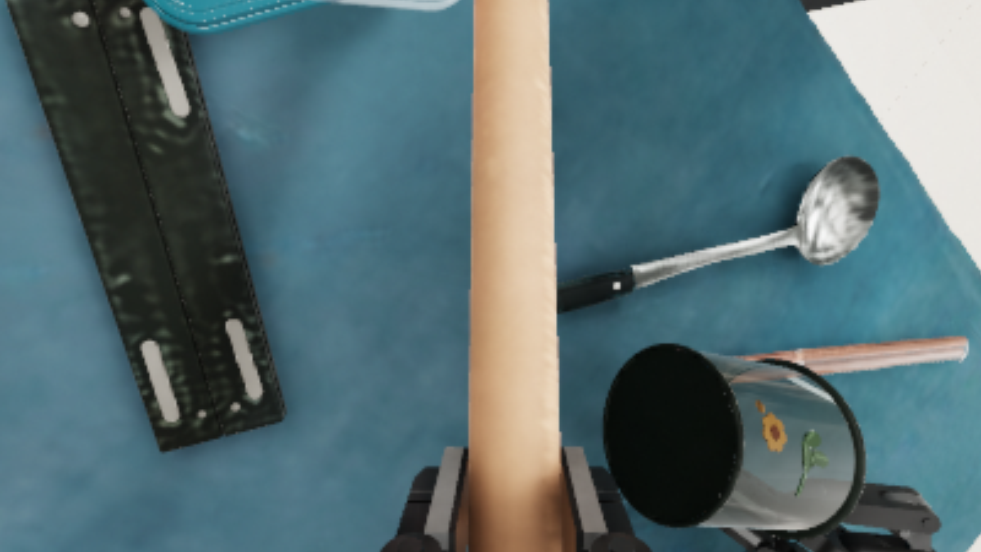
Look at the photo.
Width-wise, the black pen holder @ (700,464) comes in at 7.6 centimetres.
The actual length of the black pen holder @ (700,464) is close to 13.0 centimetres.
In this photo, of the wooden rolling pin @ (511,118) and the black pen holder @ (700,464), the more distant one is the black pen holder.
